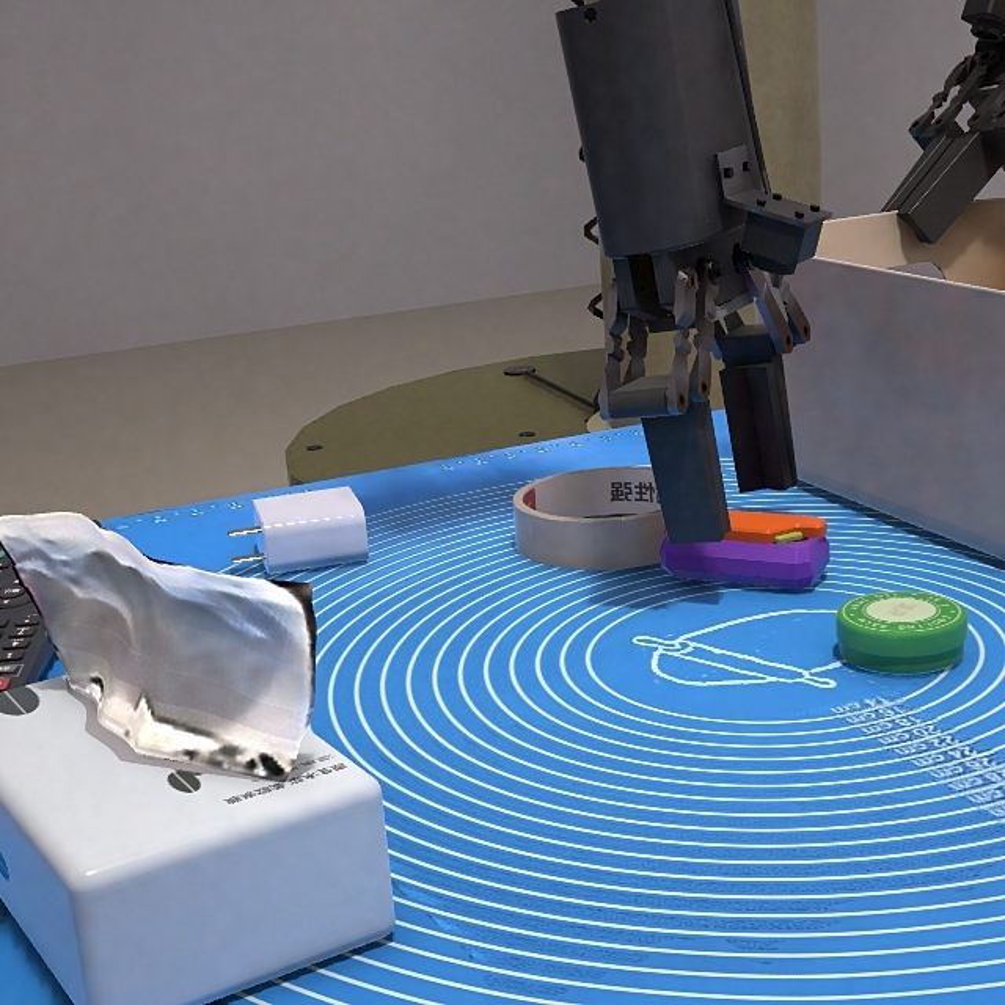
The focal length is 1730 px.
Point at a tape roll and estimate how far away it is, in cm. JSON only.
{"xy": [569, 498], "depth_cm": 81.0}
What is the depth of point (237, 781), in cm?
45.3
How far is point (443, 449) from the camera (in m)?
1.27
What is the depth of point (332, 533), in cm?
76.5
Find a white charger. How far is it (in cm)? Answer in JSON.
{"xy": [288, 542], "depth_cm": 76.2}
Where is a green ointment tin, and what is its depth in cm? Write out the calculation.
Position in the image: (930, 660)
Opposite edges: (844, 658), (960, 658)
Size in the image = 960 - 844 = 116 px
Actual size ≈ 4.0 cm
Distance from the camera = focal length × actual size / size in the image = 1730 × 4.0 / 116 = 59.7 cm
